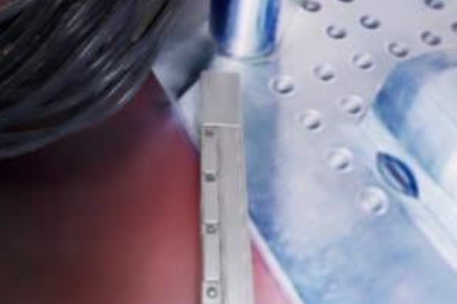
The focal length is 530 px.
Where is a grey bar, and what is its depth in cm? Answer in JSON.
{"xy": [222, 139], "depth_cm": 22.0}
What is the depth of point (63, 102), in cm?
19.6
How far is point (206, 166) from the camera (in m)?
0.212
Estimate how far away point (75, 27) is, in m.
0.191
